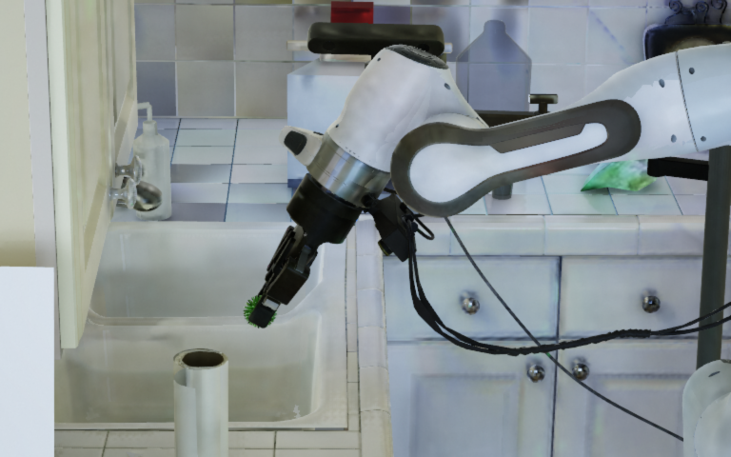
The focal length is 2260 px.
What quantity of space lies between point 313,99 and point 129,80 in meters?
1.354

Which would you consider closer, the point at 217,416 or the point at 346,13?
the point at 217,416

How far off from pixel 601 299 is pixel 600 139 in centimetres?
156.7

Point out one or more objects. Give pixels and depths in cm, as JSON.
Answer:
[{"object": "white paper roll", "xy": [208, 429], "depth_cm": 250.6}, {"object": "cabinet door", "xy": [73, 181], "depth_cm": 196.8}]

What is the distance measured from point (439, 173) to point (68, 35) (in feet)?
1.774

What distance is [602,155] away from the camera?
92.30 inches

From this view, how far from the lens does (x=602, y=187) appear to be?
3.991 m

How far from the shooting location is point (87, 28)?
2074 mm

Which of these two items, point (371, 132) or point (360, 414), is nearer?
point (371, 132)

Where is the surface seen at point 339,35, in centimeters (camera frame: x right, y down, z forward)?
(-3.2, -23.9, 280.7)

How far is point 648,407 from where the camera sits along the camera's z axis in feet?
12.965

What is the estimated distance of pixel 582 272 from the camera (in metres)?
3.868

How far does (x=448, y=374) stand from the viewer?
12.893 ft

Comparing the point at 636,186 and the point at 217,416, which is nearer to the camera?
the point at 217,416

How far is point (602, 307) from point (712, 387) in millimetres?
1403

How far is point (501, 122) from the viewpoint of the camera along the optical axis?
9.387 ft

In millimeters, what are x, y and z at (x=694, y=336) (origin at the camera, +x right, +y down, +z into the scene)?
(569, 187, 3912)

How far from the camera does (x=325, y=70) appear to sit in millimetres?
3955
